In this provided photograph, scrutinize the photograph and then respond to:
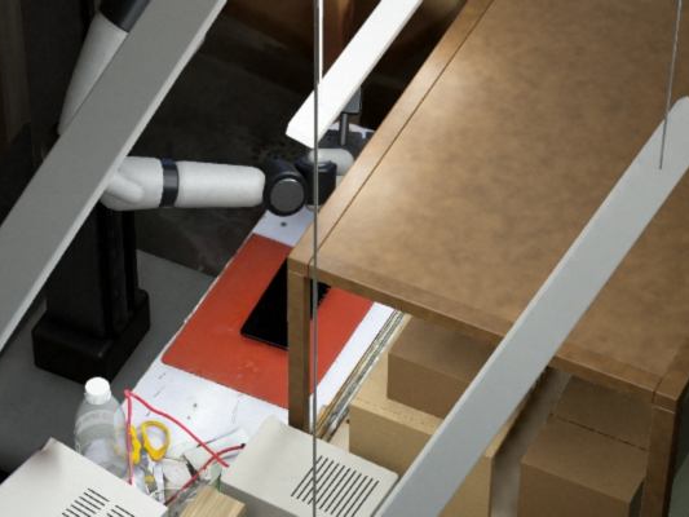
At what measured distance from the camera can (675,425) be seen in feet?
11.857

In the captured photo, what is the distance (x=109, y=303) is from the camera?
4.728 m

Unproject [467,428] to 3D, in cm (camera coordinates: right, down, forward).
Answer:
(12.1, 16.7, 307.2)

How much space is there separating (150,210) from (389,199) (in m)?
1.644

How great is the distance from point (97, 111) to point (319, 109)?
606 mm

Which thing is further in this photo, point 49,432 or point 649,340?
point 49,432

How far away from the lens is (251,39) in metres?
5.697

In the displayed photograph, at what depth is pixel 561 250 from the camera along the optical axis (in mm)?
3740

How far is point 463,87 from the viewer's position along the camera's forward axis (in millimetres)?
3935

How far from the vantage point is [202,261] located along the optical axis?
5309 millimetres

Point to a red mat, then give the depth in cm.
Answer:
[228, 352], 418.5 cm

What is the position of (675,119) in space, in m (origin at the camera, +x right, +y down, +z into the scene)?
(0.345, -0.145, 3.259)

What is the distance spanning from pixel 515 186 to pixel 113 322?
1.115 m

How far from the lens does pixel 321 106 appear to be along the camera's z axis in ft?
12.089

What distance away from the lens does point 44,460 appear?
3.856 meters

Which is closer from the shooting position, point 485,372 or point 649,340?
point 485,372

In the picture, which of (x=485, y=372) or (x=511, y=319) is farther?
(x=511, y=319)

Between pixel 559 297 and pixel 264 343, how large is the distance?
1090 millimetres
